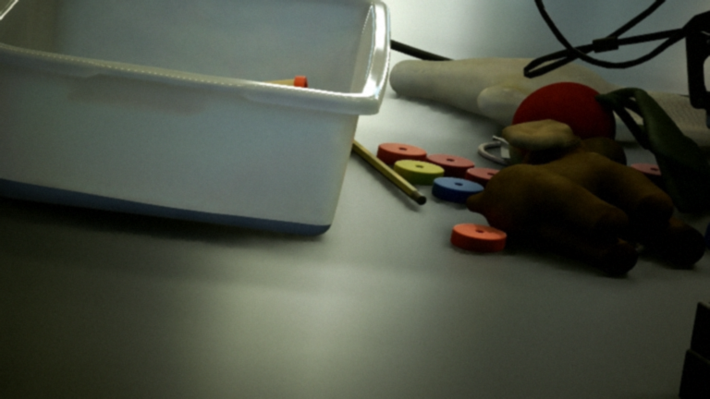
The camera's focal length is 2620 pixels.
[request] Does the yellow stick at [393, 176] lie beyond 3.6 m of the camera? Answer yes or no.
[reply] no
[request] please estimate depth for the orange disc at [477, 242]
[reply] ~1.70 m
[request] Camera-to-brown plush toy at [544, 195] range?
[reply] ~1.70 m
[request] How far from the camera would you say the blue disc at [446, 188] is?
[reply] ~1.81 m
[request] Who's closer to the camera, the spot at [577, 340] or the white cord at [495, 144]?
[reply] the spot at [577, 340]
